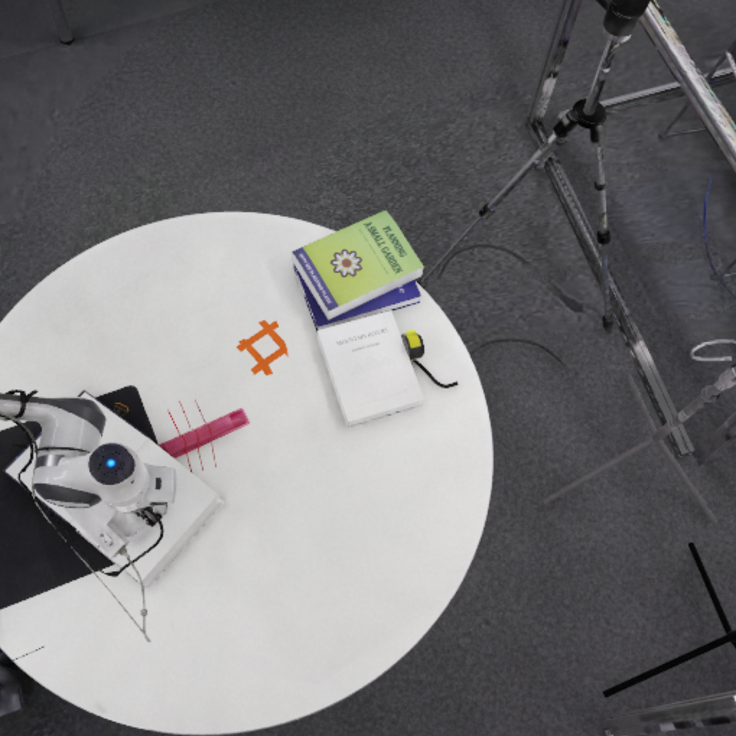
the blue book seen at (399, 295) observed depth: 2.12 meters
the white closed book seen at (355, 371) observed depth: 2.03 meters
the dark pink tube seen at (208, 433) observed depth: 1.97 meters
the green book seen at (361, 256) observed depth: 2.10 meters
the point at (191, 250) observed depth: 2.18 meters
